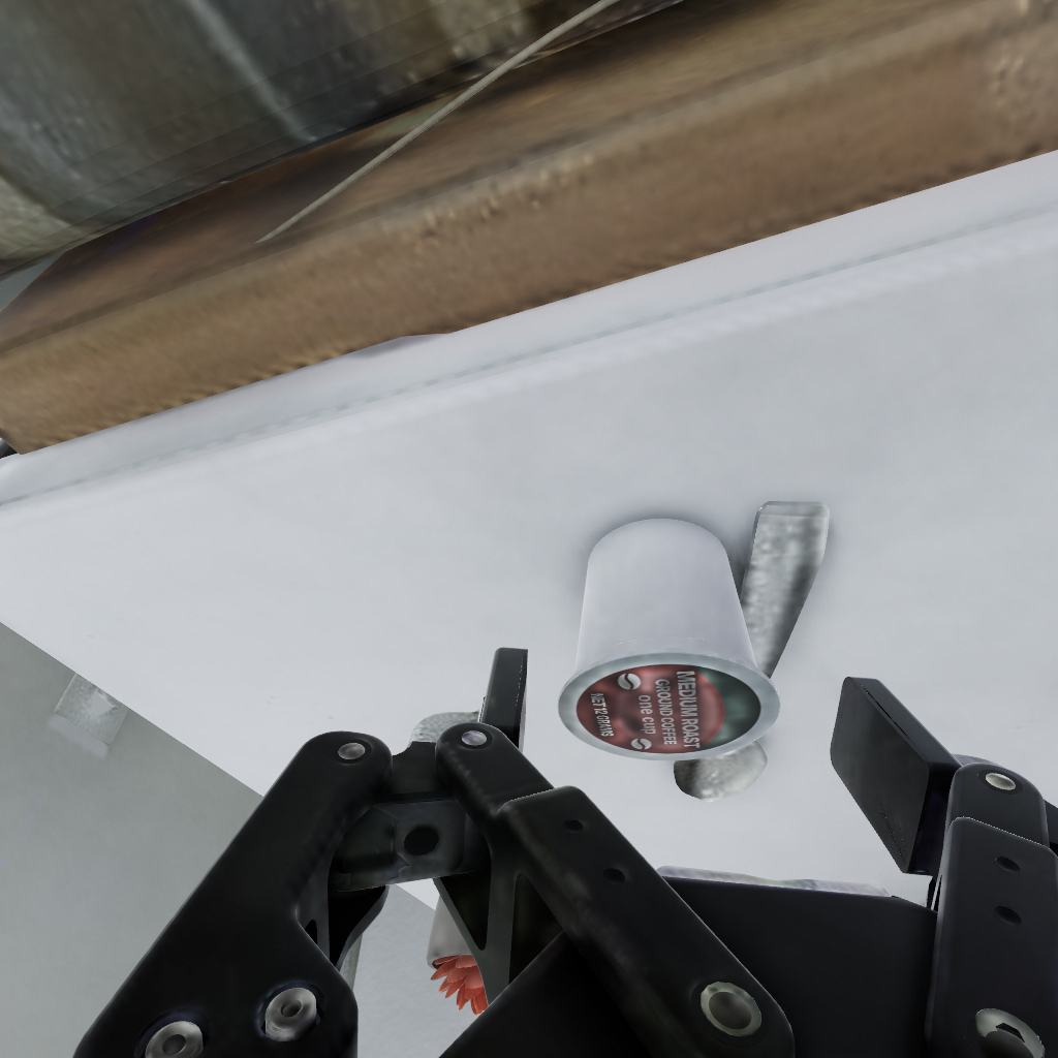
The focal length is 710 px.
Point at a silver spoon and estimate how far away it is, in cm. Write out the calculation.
Pixel: (789, 583)
Endpoints: (742, 580), (808, 592)
Size in the image = √((808 − 742)² + (592 − 580)²) = 67 px
Physical size ≈ 1.8 cm
Distance from the camera = focal length × physical size / size in the image = 710 × 1.8 / 67 = 19.1 cm
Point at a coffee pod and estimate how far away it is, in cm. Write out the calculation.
Pixel: (677, 584)
Endpoints: (605, 535), (689, 759)
Size in the image = √((689 − 605)² + (759 − 535)²) = 239 px
Physical size ≈ 5.9 cm
Distance from the camera = focal length × physical size / size in the image = 710 × 5.9 / 239 = 17.5 cm
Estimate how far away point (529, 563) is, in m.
0.196
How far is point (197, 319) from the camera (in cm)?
18.7
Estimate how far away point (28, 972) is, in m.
0.592
